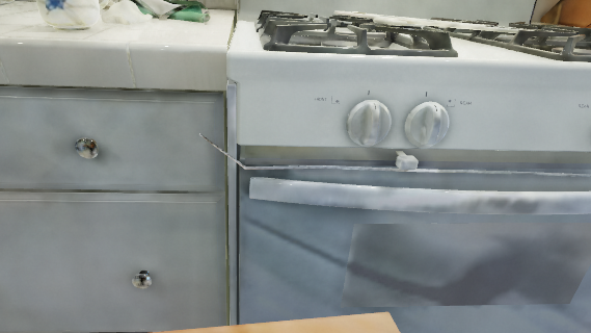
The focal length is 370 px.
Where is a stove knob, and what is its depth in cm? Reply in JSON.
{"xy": [435, 121], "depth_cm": 44.1}
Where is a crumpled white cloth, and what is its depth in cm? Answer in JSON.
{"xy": [134, 16], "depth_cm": 65.1}
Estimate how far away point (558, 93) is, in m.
0.475
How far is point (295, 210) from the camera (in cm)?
52.6
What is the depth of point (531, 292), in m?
0.619
